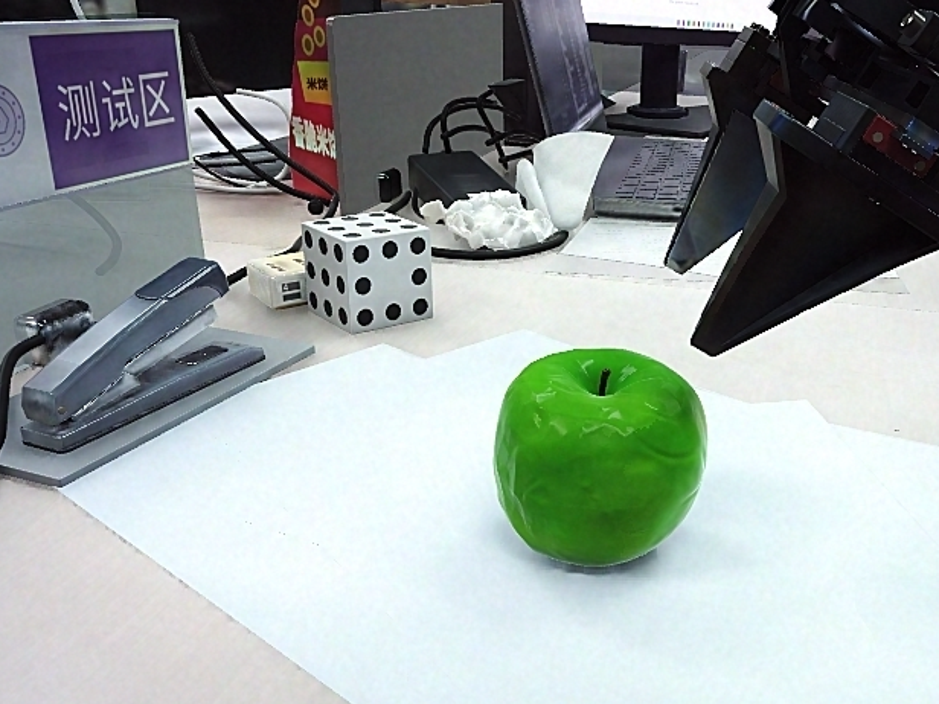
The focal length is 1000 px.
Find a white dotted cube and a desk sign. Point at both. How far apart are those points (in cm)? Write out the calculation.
White dotted cube: at (394, 250), depth ≈ 59.7 cm
Desk sign: at (131, 124), depth ≈ 58.0 cm
Gap across the image ≈ 16.5 cm
Depth gap = 59.7 − 58.0 = 1.7 cm
Straight-line distance = √(gap across the image² + depth gap²) = √(16.5² + 1.7²) = 16.6 cm
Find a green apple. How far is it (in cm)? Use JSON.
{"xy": [637, 476], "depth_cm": 33.7}
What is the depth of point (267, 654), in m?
0.323
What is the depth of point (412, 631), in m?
0.334
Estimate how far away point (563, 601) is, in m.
0.352
